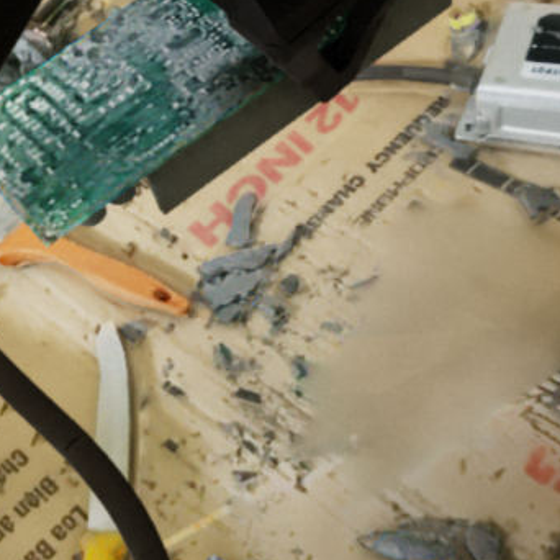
Estimate the distance between the camera and the green circuit board at column 148, row 58.
Answer: The camera is 31 cm from the green circuit board at column 148, row 58.
I need to know which is nearer the camera, pixel column 9, row 531 or pixel column 205, row 108.
Answer: Looks like pixel column 205, row 108.
How much farther from the camera is pixel column 514, row 187 than pixel column 215, row 54?
Answer: The gap is 22 cm.
I want to know how far pixel column 194, row 48 is from the camera.
Answer: Its depth is about 31 cm.
Estimate how far pixel column 500, row 410 lies from the green circuit board at column 148, row 58 in the physical scene.
Answer: Somewhere around 23 cm.
What depth does the camera see pixel column 549, row 549 at?
Answer: That's 39 cm.
For the log: distance between pixel column 194, row 48 and pixel column 549, row 549?
Answer: Best guess: 25 cm.
